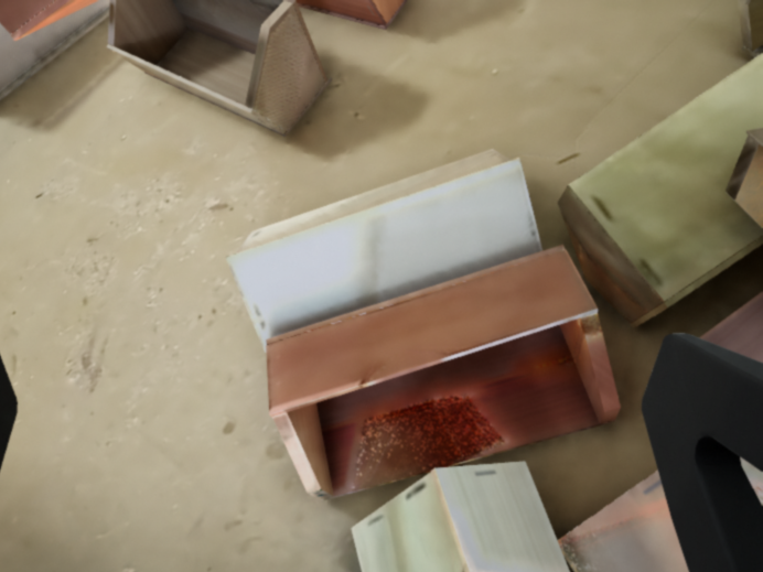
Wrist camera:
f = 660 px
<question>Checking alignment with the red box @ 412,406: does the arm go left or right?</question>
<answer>right</answer>
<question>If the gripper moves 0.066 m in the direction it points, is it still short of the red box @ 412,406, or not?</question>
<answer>Yes.</answer>
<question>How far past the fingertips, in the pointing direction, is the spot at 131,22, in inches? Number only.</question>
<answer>13.6</answer>
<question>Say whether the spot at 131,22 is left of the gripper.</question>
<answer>Yes.</answer>
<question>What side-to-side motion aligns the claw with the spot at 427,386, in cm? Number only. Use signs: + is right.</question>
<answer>+3.9</answer>
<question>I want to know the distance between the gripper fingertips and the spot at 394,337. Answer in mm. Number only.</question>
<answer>154</answer>
